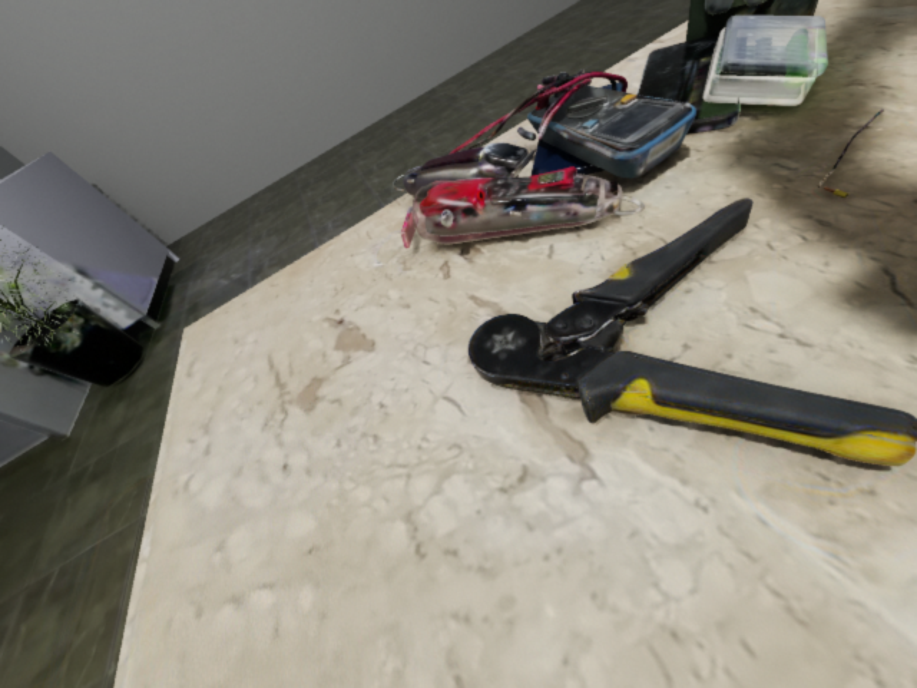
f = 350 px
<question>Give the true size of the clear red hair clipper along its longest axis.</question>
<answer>I'd guess 6.6 inches.</answer>
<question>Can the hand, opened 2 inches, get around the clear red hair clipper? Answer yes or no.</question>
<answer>Yes.</answer>
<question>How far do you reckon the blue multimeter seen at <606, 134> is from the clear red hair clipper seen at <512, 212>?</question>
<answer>I'd say 3.5 inches.</answer>
